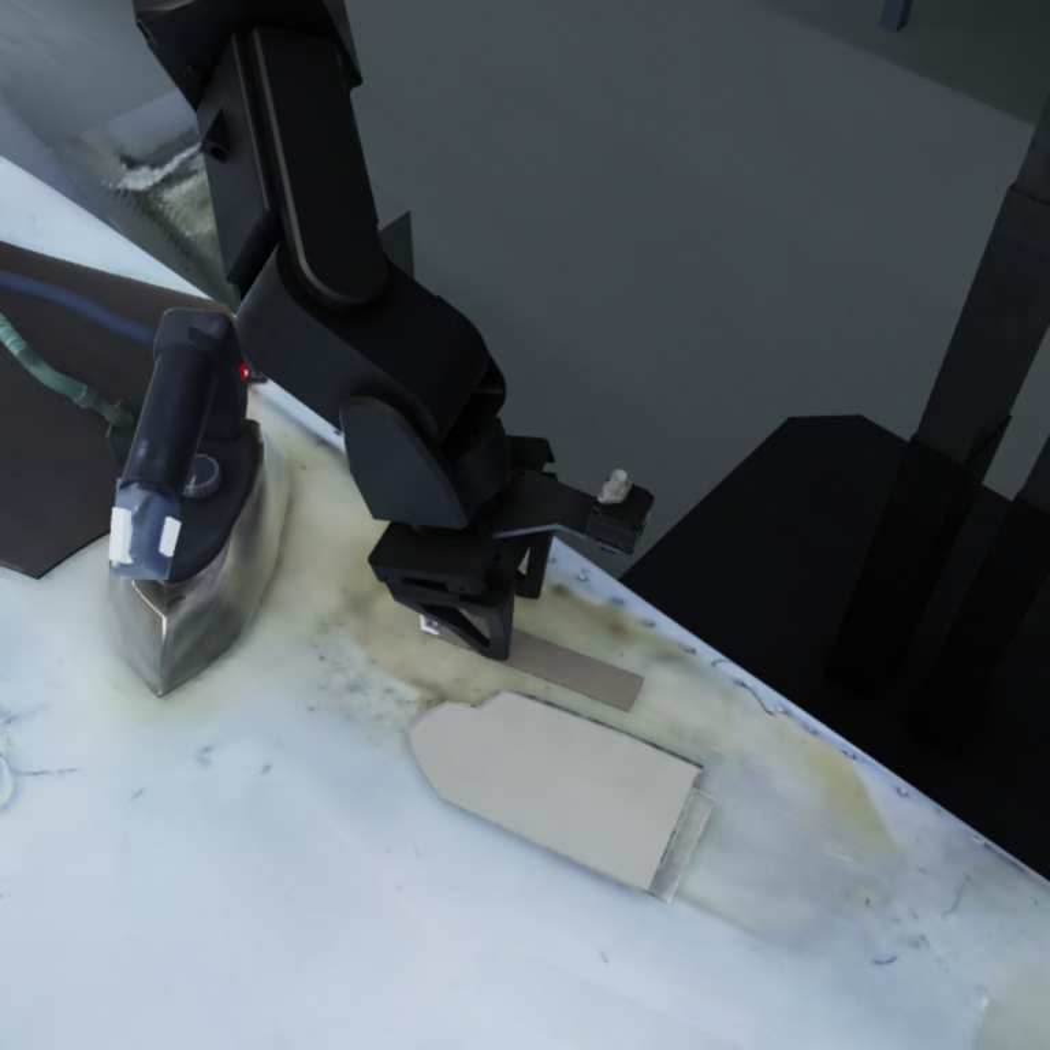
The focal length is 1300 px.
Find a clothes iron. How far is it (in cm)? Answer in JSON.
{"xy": [174, 460], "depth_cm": 68.2}
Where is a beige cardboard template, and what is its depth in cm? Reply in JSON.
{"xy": [589, 805], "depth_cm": 68.7}
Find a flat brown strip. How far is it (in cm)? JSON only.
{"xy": [546, 661], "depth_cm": 74.7}
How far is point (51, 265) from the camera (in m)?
0.95
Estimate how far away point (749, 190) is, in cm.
226.2
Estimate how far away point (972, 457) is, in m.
1.05
